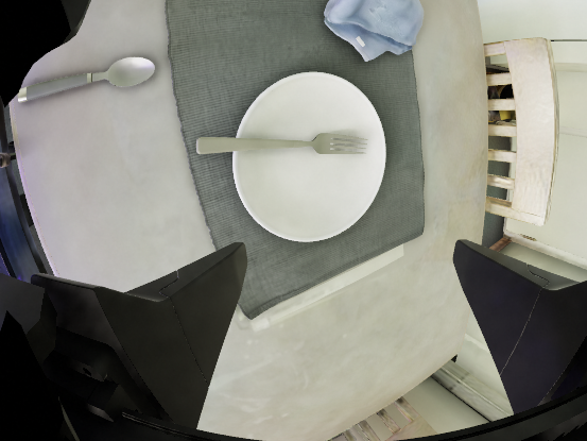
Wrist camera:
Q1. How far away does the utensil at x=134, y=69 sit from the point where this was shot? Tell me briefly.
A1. Around 233 millimetres.

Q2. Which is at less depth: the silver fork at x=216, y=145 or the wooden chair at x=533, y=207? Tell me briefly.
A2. Should be the silver fork.

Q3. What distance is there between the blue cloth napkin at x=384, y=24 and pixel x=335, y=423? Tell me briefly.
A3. Straight line: 762 millimetres.

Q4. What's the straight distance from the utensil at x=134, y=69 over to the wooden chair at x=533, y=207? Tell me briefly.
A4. Just about 762 millimetres.

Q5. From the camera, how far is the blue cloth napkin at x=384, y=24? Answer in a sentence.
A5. It's about 289 millimetres away.

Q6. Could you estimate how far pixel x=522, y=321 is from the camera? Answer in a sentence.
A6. It's roughly 60 millimetres from the lens.

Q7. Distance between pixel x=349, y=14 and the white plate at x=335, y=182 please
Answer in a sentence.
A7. I'd say 208 millimetres.

